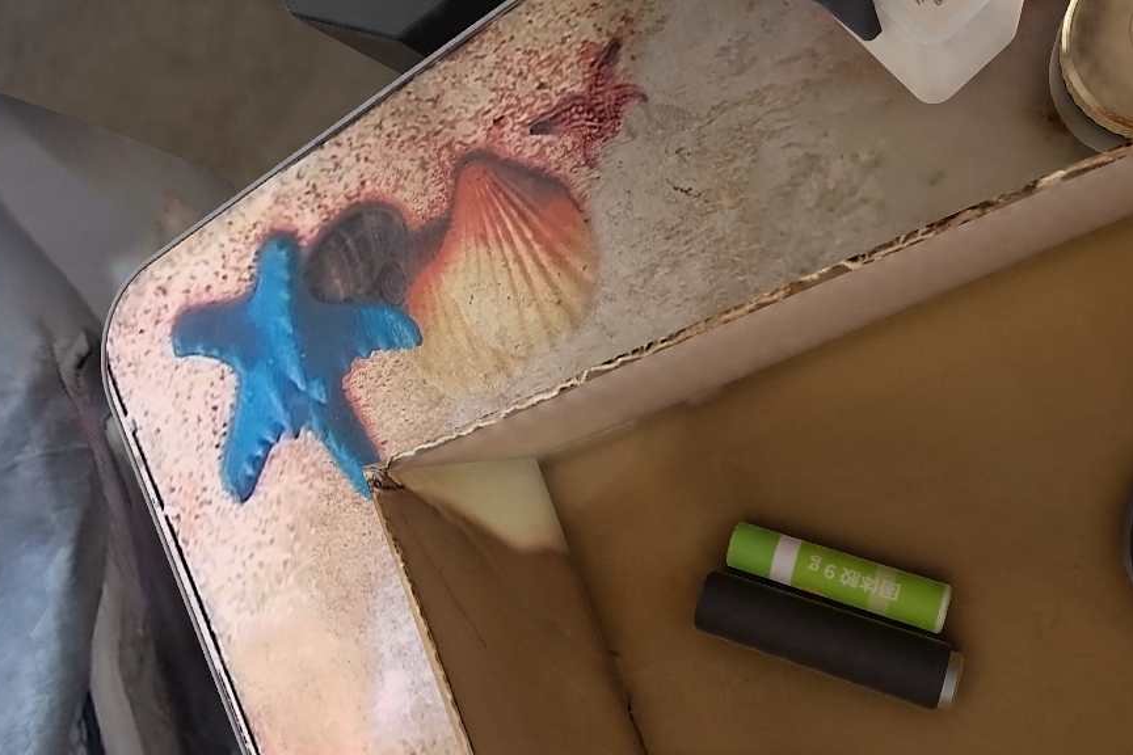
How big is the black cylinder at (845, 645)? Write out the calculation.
Actual size ≈ 7.8 cm
Endpoints: (699, 597), (958, 683)
Apparent size = √((958 − 699)² + (683 − 597)²) = 273 px
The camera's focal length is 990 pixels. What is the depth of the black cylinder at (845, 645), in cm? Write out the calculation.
Depth = focal length × actual size / apparent size = 990 × 7.8 / 273 = 28.3 cm
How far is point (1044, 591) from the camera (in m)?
0.293
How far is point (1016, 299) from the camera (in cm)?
29.6
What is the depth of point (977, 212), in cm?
20.4
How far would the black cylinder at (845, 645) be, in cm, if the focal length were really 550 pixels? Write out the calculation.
Depth = focal length × actual size / apparent size = 550 × 7.8 / 273 = 15.7 cm
